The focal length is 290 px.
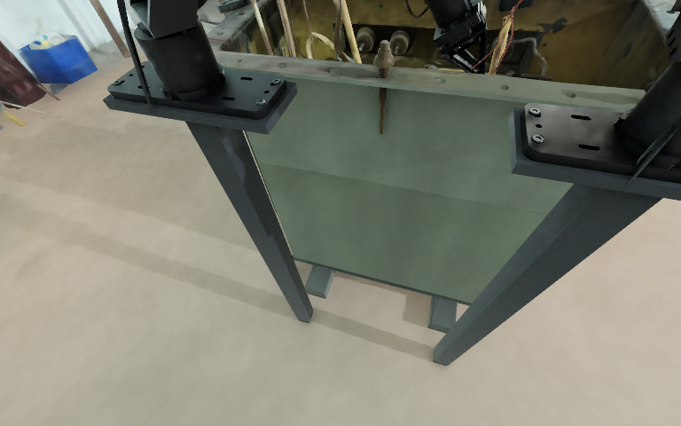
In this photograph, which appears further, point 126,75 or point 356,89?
point 356,89

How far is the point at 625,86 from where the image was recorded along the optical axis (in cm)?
46.9

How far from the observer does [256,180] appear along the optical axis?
460 millimetres

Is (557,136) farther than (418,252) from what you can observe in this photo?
No

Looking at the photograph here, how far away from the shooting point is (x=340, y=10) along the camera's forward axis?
40.4 centimetres

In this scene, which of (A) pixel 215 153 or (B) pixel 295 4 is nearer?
(A) pixel 215 153

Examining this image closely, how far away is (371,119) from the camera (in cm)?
50.3

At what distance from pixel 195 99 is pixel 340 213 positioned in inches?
19.06

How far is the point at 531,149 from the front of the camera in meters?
0.237

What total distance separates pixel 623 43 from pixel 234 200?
70.5 cm

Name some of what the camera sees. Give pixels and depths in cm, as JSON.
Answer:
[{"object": "electrical terminal", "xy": [400, 40], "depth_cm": 68.1}, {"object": "tapered rod fitting", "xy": [385, 61], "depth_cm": 38.3}, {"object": "pale yellow insulated sleeves", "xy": [356, 56], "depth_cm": 45.2}]

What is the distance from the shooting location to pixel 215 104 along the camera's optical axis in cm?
30.1

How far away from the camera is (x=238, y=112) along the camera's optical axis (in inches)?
11.68

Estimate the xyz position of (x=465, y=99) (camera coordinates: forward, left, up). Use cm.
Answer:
(42.8, -18.2, 16.5)

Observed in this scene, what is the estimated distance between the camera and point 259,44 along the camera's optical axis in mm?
592

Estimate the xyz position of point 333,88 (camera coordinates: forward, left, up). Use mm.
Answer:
(478, 11, 203)

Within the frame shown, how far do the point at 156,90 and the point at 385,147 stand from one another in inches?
14.16

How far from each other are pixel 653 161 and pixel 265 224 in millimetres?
478
